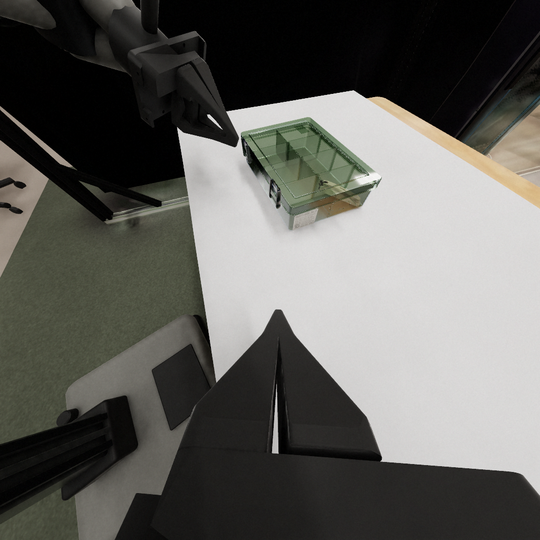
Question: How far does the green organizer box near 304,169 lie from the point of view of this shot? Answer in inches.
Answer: 9.1 in

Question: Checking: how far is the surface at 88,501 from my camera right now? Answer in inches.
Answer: 17.9 in

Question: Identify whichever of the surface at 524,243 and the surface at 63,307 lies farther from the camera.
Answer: the surface at 63,307

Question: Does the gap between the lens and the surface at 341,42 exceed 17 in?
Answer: yes

